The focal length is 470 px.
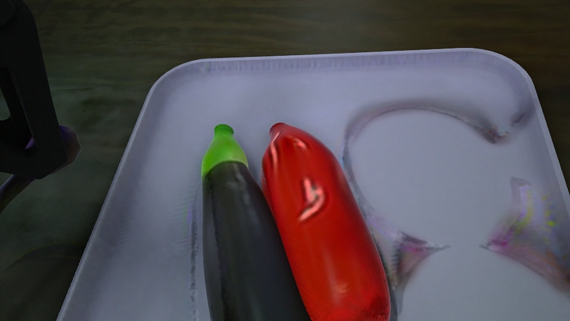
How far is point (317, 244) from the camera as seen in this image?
0.185 metres

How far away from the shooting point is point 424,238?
0.217 meters

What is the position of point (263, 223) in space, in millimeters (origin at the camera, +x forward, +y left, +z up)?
(201, 9, -27)

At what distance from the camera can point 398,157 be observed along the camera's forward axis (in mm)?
248

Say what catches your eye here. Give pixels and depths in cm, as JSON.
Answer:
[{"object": "red chili pepper", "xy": [304, 173], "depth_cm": 20.9}, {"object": "dark purple eggplant", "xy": [247, 267], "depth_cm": 18.3}]

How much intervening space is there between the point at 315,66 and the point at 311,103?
0.093ft

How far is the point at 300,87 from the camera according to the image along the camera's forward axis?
0.294m

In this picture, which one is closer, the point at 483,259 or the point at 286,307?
the point at 286,307

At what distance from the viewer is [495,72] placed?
0.273 m

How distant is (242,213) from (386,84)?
0.432 feet

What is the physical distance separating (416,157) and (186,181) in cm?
12.3

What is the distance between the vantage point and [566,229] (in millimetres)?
202

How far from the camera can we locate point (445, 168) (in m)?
0.239

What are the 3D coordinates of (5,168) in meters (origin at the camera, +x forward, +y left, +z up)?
(0.183, 0.108, -0.003)

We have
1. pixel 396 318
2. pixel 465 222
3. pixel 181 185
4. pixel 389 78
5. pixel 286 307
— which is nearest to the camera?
pixel 286 307

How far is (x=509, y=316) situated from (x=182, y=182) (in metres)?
0.169

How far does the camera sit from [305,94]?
0.289 m

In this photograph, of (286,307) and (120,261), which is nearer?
(286,307)
